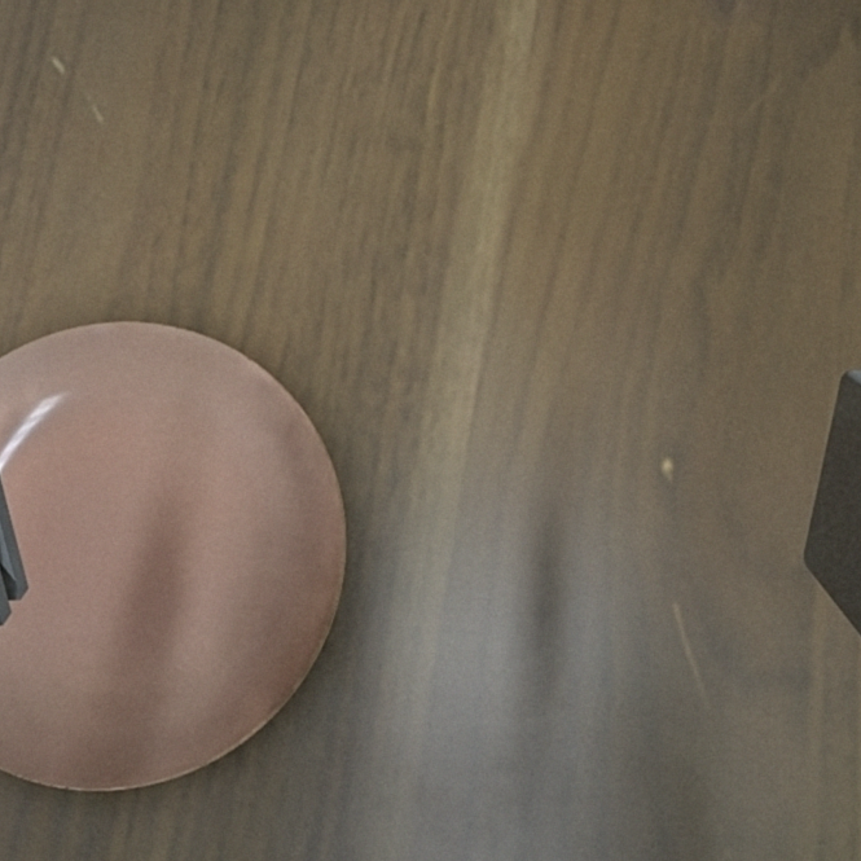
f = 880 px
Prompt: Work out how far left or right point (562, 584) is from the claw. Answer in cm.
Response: Estimate: 3.6 cm to the right.

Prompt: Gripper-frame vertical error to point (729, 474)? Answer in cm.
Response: The gripper should go 5.0 cm down.

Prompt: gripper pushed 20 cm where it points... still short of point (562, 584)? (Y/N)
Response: N

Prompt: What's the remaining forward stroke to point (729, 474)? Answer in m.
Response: Roughly 0.107 m ahead of the tips.

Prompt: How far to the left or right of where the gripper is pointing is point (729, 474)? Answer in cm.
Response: About 7.3 cm to the right, I think.

